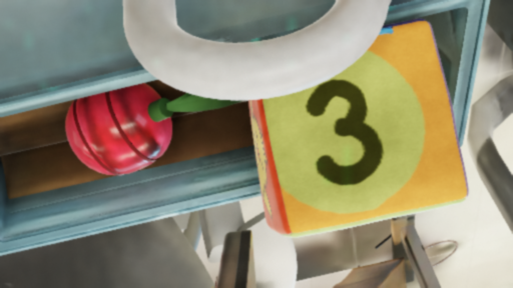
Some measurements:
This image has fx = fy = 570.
How far does the grey faucet spout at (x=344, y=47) sit from the gripper fingertips? approx. 2.5 inches
offset fingertips→the spot at (x=146, y=19), gripper frame, all three axes 3.1 inches to the left, 2.3 inches up, 2.0 inches forward
am i left of the spot at (x=42, y=154) no
Quick one: is the spot at (x=62, y=134) leftward of the tool tip? yes
Estimate the camera's range to the spot at (x=62, y=134). approx. 12.0 inches
2 inches forward along the gripper axis — would that still leave it short of the spot at (x=42, y=154)? yes
